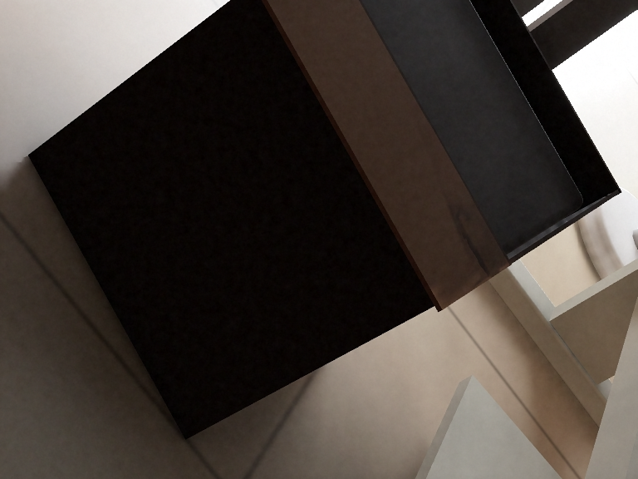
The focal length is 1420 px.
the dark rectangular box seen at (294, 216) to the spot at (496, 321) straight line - 0.70 m.
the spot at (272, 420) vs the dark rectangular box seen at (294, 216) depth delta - 0.22 m.
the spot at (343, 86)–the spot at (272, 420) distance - 0.48 m.
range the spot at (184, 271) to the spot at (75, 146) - 0.15 m.
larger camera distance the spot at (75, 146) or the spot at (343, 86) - The spot at (75, 146).
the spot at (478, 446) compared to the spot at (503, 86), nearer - The spot at (503, 86).
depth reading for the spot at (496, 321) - 1.83 m.
